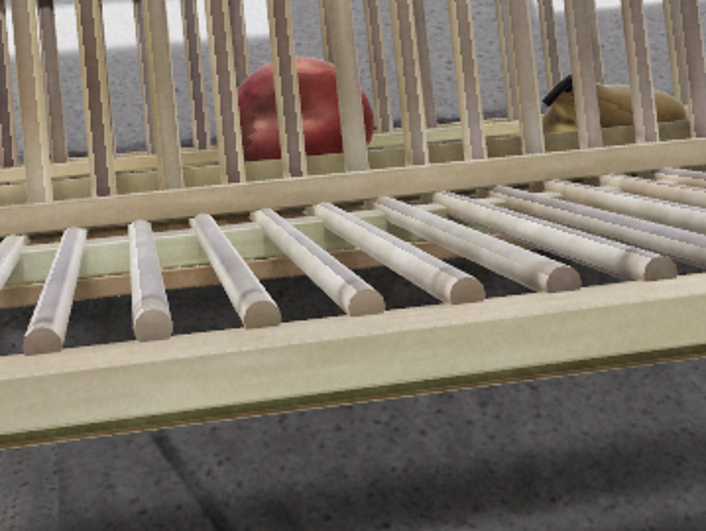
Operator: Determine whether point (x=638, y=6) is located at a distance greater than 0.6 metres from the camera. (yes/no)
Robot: No.
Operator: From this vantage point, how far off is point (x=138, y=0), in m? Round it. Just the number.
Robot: 0.57
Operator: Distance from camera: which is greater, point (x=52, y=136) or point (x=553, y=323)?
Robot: point (x=52, y=136)
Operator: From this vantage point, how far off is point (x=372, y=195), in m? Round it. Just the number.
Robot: 0.44
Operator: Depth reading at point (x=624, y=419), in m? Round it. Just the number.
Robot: 0.55
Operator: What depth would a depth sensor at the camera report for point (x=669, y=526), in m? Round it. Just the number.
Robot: 0.52
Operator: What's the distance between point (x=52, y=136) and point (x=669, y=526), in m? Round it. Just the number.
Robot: 0.32
